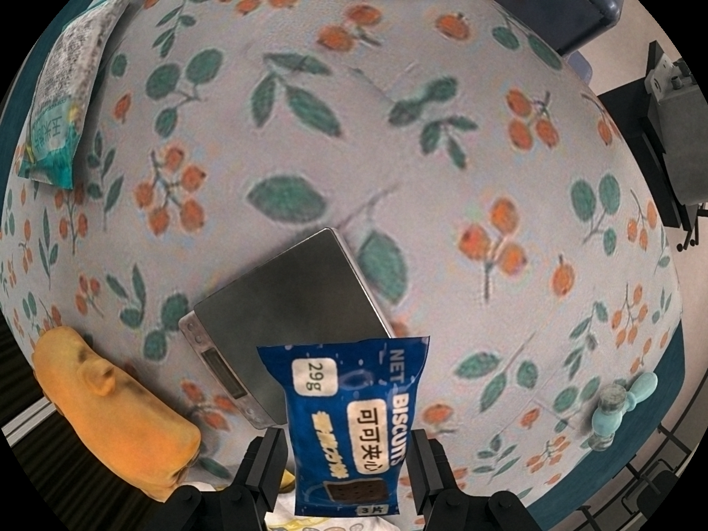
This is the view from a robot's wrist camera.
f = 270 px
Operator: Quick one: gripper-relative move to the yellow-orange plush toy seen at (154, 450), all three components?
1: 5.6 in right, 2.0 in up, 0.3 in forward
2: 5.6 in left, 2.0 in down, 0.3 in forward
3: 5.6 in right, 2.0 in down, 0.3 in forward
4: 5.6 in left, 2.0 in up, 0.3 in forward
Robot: 2
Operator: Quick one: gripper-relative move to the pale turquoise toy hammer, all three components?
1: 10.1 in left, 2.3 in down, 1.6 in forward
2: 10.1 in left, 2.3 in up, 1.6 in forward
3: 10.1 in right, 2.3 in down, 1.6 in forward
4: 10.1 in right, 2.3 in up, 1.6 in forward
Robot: 3
